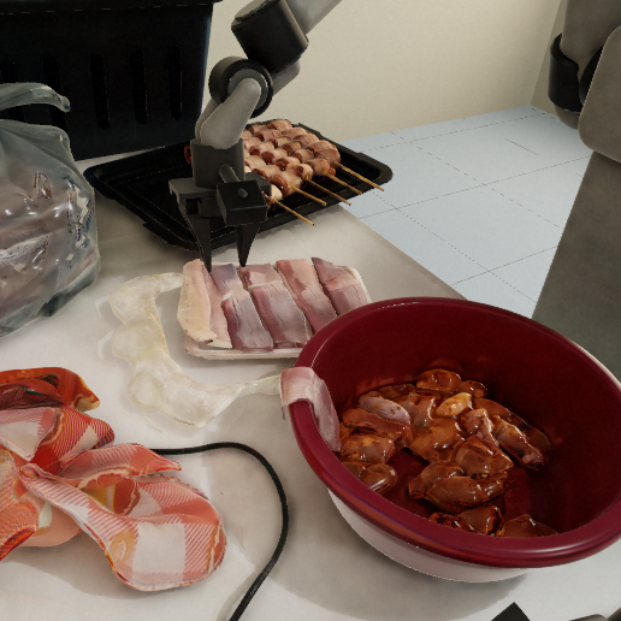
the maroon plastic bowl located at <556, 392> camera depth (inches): 23.6
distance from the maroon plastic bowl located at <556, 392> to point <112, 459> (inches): 15.8
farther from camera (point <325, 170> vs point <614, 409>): point <325, 170>
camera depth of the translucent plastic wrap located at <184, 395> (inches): 23.5
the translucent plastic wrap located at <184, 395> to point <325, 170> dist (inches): 21.1
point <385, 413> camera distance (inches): 23.9
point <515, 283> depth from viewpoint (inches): 97.9
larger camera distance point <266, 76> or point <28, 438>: point <266, 76>
